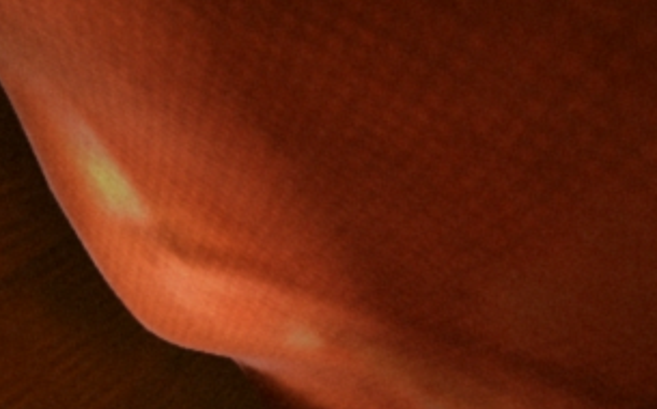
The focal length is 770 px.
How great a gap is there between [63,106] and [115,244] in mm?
11

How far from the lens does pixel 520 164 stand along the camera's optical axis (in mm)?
24

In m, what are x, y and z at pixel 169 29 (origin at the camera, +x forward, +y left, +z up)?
(0.027, 0.006, 0.006)

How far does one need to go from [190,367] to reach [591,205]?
0.212 ft

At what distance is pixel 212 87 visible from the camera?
2.9cm

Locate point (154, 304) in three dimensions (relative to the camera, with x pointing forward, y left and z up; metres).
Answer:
(0.056, 0.012, -0.007)

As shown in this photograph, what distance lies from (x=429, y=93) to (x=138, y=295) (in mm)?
38

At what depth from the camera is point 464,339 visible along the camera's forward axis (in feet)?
0.125

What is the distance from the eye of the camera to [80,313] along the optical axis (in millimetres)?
71

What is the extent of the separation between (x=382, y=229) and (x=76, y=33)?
15mm

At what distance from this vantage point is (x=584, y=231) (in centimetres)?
2.5

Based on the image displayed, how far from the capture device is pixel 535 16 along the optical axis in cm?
2.0

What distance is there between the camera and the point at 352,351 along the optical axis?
5.0 centimetres

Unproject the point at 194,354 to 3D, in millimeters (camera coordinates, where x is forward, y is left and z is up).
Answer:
(82, 14, -16)

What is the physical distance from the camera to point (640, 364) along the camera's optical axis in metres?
0.030

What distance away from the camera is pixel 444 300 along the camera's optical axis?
3.5 centimetres

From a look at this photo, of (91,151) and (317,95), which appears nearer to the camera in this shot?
(317,95)

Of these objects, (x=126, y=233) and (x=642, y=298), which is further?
(x=126, y=233)
